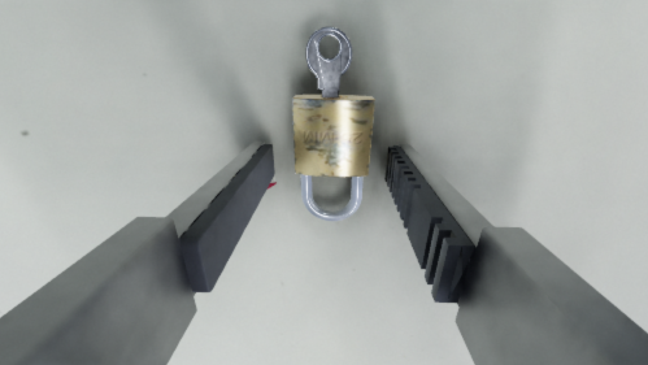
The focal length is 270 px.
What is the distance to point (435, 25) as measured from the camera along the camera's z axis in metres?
0.075

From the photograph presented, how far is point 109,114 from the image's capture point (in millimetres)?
92

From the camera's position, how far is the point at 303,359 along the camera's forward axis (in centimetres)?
14.1

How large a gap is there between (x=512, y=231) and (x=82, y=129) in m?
0.128

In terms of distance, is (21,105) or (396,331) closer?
(21,105)

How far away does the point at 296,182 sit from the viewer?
9.8 centimetres

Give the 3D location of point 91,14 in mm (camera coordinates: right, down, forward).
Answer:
(-69, -49, 79)

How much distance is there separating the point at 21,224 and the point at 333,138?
0.460 feet

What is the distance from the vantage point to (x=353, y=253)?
4.34 inches

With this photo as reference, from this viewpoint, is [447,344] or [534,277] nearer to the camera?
[534,277]

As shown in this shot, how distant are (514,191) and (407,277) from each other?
0.172ft

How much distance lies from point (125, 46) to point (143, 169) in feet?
0.136

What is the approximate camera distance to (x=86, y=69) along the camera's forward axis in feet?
0.281

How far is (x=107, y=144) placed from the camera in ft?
0.316

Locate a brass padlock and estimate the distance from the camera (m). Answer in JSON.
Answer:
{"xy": [325, 146], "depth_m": 0.080}

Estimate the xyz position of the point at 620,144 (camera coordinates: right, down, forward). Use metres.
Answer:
(0.094, -0.012, 0.085)

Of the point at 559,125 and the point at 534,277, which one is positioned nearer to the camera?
the point at 534,277

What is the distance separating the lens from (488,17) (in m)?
0.073
